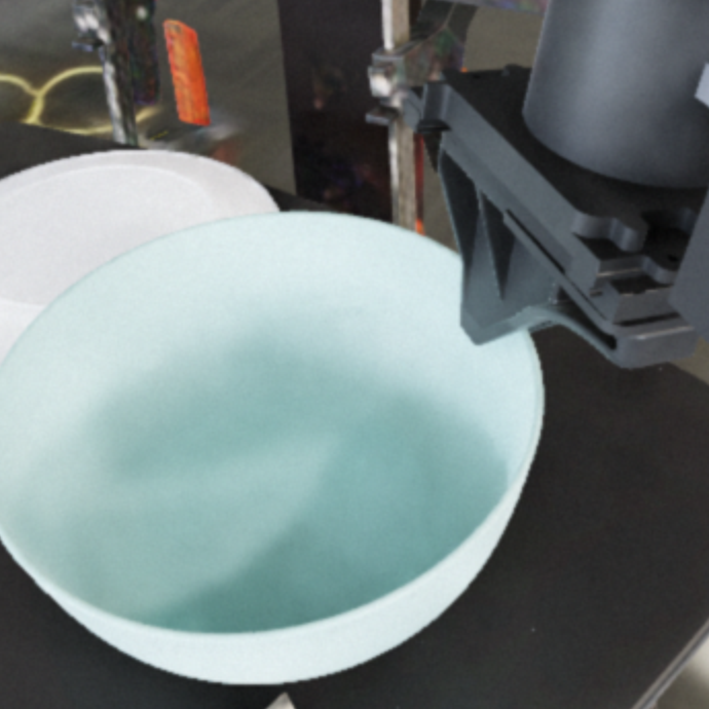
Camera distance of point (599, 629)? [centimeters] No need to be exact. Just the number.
34
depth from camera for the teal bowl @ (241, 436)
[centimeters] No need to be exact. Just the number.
39
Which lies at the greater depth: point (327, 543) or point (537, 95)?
point (327, 543)
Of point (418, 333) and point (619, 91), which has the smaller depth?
point (619, 91)
